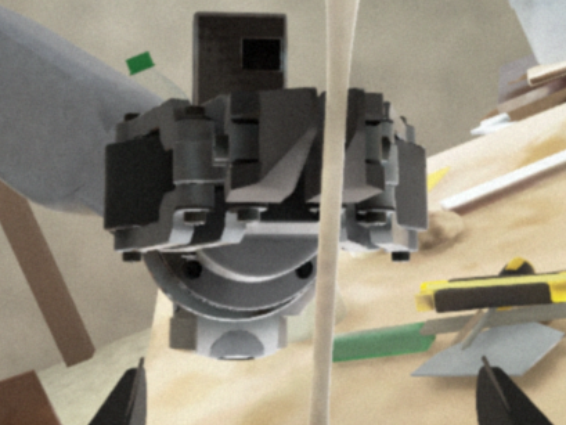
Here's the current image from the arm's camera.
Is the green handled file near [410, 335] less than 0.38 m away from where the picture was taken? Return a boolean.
False
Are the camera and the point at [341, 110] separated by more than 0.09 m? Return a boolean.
True
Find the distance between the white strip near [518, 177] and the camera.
Approx. 1.099 m.
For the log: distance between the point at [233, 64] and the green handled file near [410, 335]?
Approx. 0.440 m.
